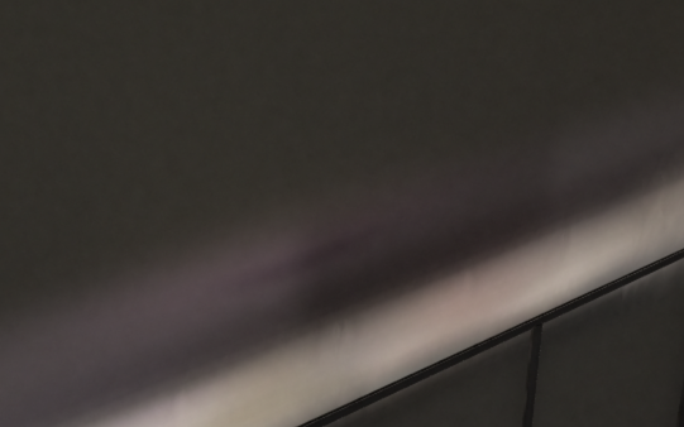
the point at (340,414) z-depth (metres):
2.05
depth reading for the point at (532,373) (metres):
2.40
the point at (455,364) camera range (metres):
2.22
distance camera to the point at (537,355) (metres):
2.39
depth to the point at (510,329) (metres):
2.30
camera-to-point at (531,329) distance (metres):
2.35
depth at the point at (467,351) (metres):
2.23
